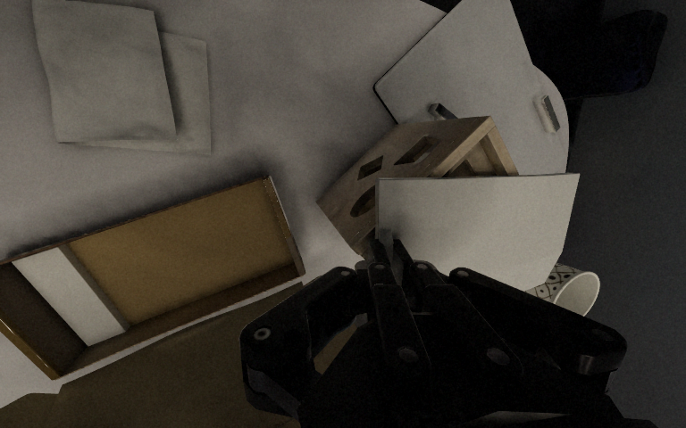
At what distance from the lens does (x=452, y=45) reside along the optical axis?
291 millimetres

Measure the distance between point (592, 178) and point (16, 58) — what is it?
192.8cm

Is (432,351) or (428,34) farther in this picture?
(428,34)

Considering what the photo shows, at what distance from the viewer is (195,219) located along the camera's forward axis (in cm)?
26.8

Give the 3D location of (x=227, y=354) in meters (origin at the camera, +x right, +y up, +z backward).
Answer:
(-0.109, -0.133, -0.229)

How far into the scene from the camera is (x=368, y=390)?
0.06 meters

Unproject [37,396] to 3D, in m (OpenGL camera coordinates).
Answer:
(-0.282, -0.169, -0.225)

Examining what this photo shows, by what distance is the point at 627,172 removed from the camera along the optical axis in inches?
45.61

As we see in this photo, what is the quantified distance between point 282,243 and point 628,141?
5.525 feet

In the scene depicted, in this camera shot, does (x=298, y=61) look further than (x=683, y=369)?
No

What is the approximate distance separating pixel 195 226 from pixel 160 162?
2.90 inches

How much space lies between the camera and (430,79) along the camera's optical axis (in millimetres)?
295

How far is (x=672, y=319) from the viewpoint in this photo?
1.10 metres

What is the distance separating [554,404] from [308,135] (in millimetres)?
275

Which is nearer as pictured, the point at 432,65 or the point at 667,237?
the point at 432,65

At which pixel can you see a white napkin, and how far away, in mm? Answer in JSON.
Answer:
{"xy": [114, 53], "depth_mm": 200}

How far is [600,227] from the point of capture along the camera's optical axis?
1289 mm

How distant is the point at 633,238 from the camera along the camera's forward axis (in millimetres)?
1174

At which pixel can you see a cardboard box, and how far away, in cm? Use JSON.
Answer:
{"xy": [149, 283], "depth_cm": 27.4}
